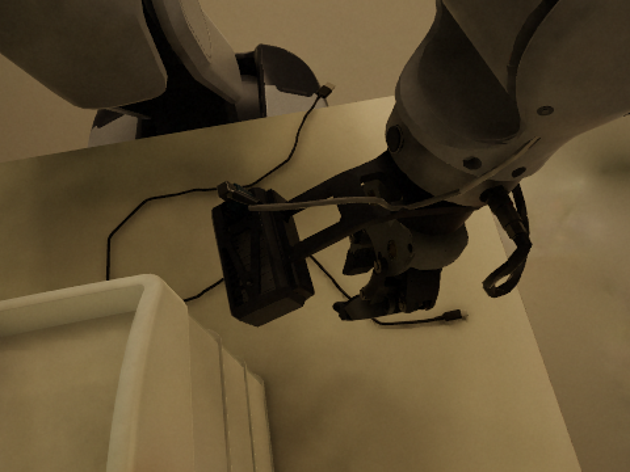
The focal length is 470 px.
1. From where this photo was taken, how far away is the spot at pixel <520, 387>? Report lengths in mm. Digits only.
415
2. Would you say the black cable located at <326, 93> lies more than 300 mm from where the camera is? Reply YES or NO.
YES
3. From where the camera sits, does the spot at pixel <55, 130> lie nearer than the spot at pixel <621, 7>? Reply YES or NO.
NO
4. Determine whether the spot at pixel <302, 293> is located at a distance greater than 520 mm from the camera. Reply YES or NO.
NO
5. Estimate depth: the spot at pixel <143, 245>. Report lengths in mm. Digits only.
545
6. Range to the spot at pixel <4, 260>? Report lengths in mm. Digits only.
559
7. Tell me how far into the scene the spot at pixel <337, 253> sits, measured from the camera. Report lengths in mm. Digits only.
507
